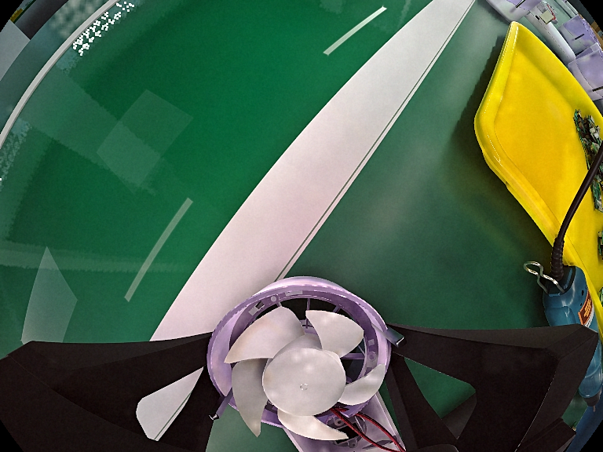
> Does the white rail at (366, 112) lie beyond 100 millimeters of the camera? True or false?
True.
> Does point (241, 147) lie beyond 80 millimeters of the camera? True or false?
True.
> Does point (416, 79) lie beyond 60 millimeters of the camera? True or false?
True.
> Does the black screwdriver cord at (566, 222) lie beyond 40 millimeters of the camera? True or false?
True.
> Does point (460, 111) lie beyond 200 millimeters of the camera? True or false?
False.
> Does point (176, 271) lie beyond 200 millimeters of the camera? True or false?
False.
